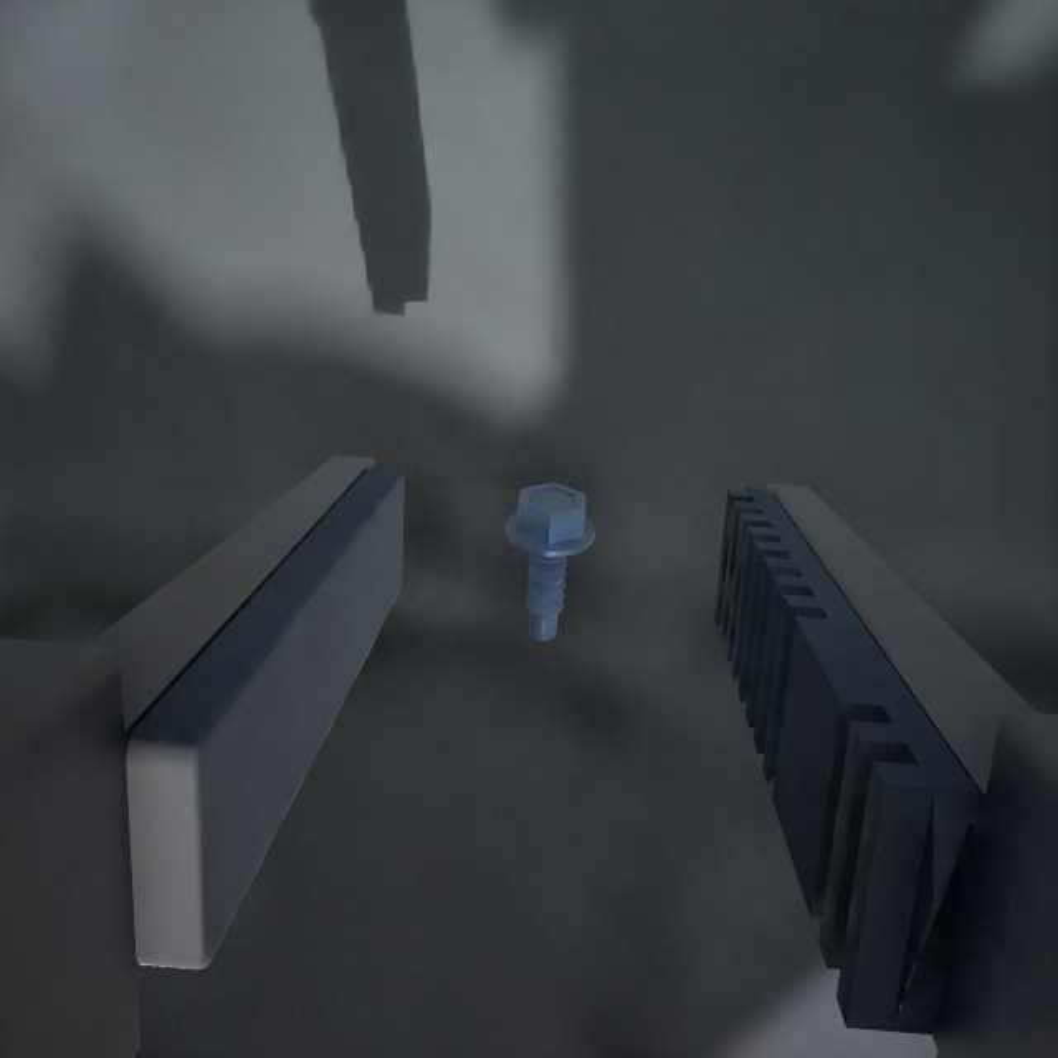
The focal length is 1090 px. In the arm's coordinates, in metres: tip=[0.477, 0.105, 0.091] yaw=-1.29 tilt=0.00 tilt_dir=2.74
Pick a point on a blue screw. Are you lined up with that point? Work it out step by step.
Blue screw: at (538, 524)
Going straight down, the gripper lands at: (571, 456)
Error right in the image ≈ -0.004 m
Error up in the image ≈ -0.006 m
Image right, in the arm's axes = (cos(yaw), sin(yaw)) = (cos(-1.29), sin(-1.29)) = (0.277, -0.961)
Image up, in the arm's axes = (-sin(yaw), cos(yaw)) = (0.961, 0.277)
Move = error right * image right + error up * image up = -0.004 * (0.277, -0.961) + (-0.006) * (0.961, 0.277) = (-0.007, 0.002) m
Goal = tip + move = (0.477, 0.105) + (-0.007, 0.002) = (0.470, 0.107) m
Length of the move = sqrt((-0.007)^2 + 0.002^2) = 0.007 m
Lined up (within 0.02 m)? 0.007 < 0.02, so yes
